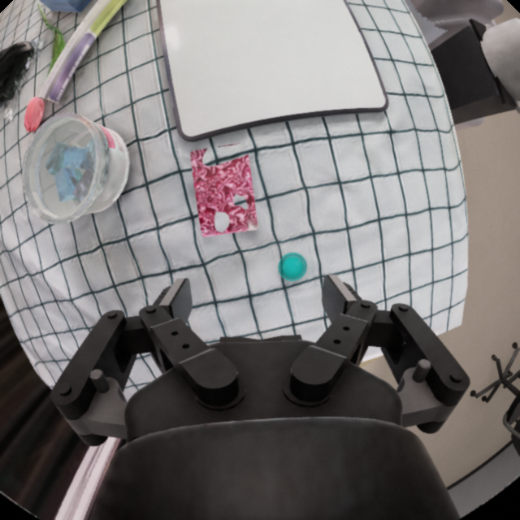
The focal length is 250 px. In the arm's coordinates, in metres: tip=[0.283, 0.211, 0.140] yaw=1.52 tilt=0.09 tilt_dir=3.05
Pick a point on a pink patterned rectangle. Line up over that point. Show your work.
Pink patterned rectangle: at (236, 180)
Going straight down, the gripper lands at: (254, 255)
Offset right in the picture ≈ -0.017 m
Offset up in the picture ≈ 0.074 m
Picture right, in the arm's axes = (cos(yaw), sin(yaw)) = (cos(1.52), sin(1.52)) = (0.051, 0.999)
Picture up, in the arm's axes = (-sin(yaw), cos(yaw)) = (-0.999, 0.051)
Move = offset right × picture right + offset up × picture up = -0.017 × (0.051, 0.999) + 0.074 × (-0.999, 0.051) = (-0.075, -0.013) m
Goal = tip + move = (0.283, 0.211) + (-0.075, -0.013) = (0.208, 0.198) m
Length of the move = √((-0.075)² + (-0.013)²) = 0.076 m
Lined up to begin with (within 0.02 m)? 0.076 ≥ 0.02, so no
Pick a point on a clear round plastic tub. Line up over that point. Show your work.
Clear round plastic tub: at (112, 181)
Going straight down, the gripper lands at: (254, 255)
Offset right in the picture ≈ -0.132 m
Offset up in the picture ≈ 0.080 m
Picture right, in the arm's axes = (cos(yaw), sin(yaw)) = (cos(1.52), sin(1.52)) = (0.051, 0.999)
Picture up, in the arm's axes = (-sin(yaw), cos(yaw)) = (-0.999, 0.051)
Move = offset right × picture right + offset up × picture up = -0.132 × (0.051, 0.999) + 0.080 × (-0.999, 0.051) = (-0.087, -0.128) m
Goal = tip + move = (0.283, 0.211) + (-0.087, -0.128) = (0.196, 0.083) m
Length of the move = √((-0.087)² + (-0.128)²) = 0.155 m
Lined up to begin with (within 0.02 m)? 0.155 ≥ 0.02, so no
